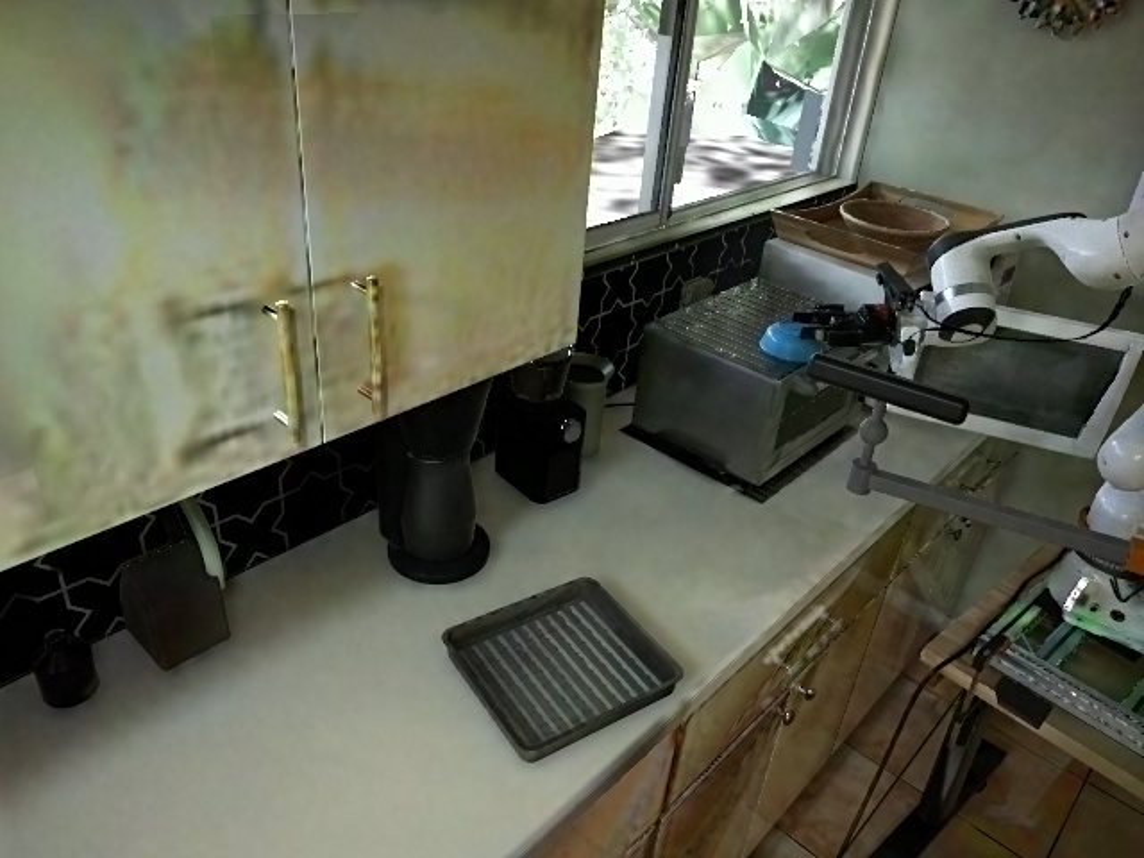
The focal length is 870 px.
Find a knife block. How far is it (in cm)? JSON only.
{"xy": [177, 587], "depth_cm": 116.6}
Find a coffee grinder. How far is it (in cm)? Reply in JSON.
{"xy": [528, 445], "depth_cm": 154.3}
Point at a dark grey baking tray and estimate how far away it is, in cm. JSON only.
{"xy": [549, 683], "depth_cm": 122.1}
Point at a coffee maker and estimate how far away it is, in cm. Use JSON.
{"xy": [431, 426], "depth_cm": 124.6}
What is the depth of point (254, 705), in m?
1.153
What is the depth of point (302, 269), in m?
0.806
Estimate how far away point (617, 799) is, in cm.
116.5
